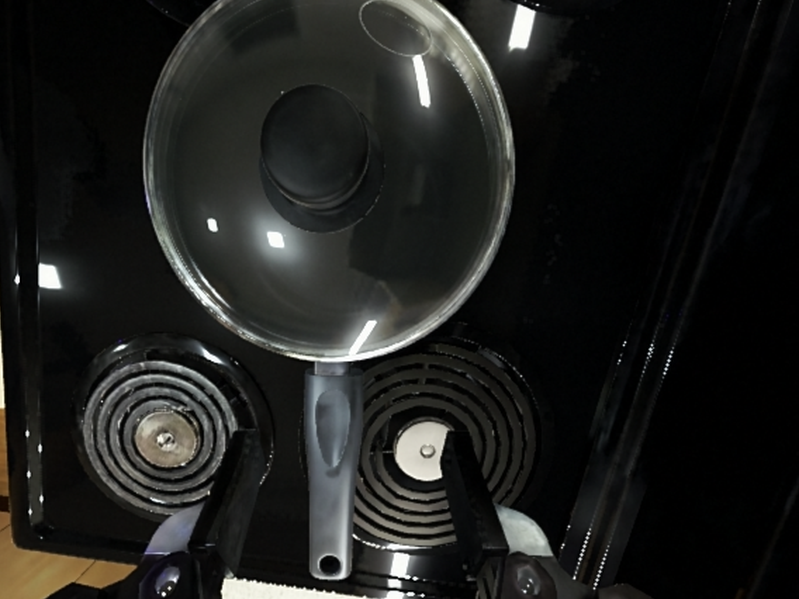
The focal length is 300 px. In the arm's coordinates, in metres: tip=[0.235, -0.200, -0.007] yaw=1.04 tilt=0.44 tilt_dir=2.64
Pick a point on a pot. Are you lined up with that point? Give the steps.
Pot: pixel (334, 484)
Going straight down, the gripper lands at: (356, 376)
Gap right in the image ≈ -0.014 m
Gap up in the image ≈ -0.065 m
Image right, in the arm's axes = (cos(yaw), sin(yaw)) = (cos(1.04), sin(1.04)) = (0.506, 0.862)
Image up, in the arm's axes = (-sin(yaw), cos(yaw)) = (-0.862, 0.506)
Move = gap right · image right + gap up · image up = -0.014 · (0.506, 0.862) + (-0.065) · (-0.862, 0.506) = (0.049, -0.045) m
Goal = tip + move = (0.235, -0.200) + (0.049, -0.045) = (0.284, -0.245) m
Distance to move = √(0.049² + (-0.045)²) = 0.067 m
Lined up (within 0.02 m)? 0.067 ≥ 0.02, so no
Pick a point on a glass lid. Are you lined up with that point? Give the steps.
Glass lid: pixel (332, 238)
Going straight down, the gripper lands at: (356, 376)
Gap right in the image ≈ -0.011 m
Gap up in the image ≈ 0.077 m
Image right, in the arm's axes = (cos(yaw), sin(yaw)) = (cos(1.04), sin(1.04)) = (0.506, 0.862)
Image up, in the arm's axes = (-sin(yaw), cos(yaw)) = (-0.862, 0.506)
Move = gap right · image right + gap up · image up = -0.011 · (0.506, 0.862) + 0.077 · (-0.862, 0.506) = (-0.072, 0.029) m
Goal = tip + move = (0.235, -0.200) + (-0.072, 0.029) = (0.163, -0.171) m
Distance to move = √((-0.072)² + 0.029²) = 0.078 m
Lined up (within 0.02 m)? 0.078 ≥ 0.02, so no
